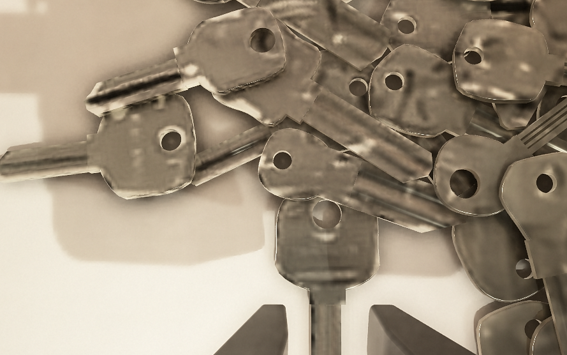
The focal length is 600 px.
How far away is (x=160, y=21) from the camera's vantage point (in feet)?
0.460

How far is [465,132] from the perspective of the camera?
13.1 centimetres

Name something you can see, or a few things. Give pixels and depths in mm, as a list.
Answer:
- key (326,278): 130 mm

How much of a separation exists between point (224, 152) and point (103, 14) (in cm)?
4.5

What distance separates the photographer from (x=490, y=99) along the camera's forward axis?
0.128 metres

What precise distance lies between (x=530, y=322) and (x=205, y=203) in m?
0.076

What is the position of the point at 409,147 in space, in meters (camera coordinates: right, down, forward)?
(0.027, -0.006, 0.128)

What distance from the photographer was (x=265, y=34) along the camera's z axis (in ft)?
0.445

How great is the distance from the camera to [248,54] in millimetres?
133

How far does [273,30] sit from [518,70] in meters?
0.054

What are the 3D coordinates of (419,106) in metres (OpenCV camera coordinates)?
(0.030, -0.016, 0.132)

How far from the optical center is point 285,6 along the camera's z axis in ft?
0.446

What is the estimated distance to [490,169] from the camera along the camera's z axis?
128 mm

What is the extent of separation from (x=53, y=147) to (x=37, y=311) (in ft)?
0.121

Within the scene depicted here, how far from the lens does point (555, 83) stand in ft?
0.421
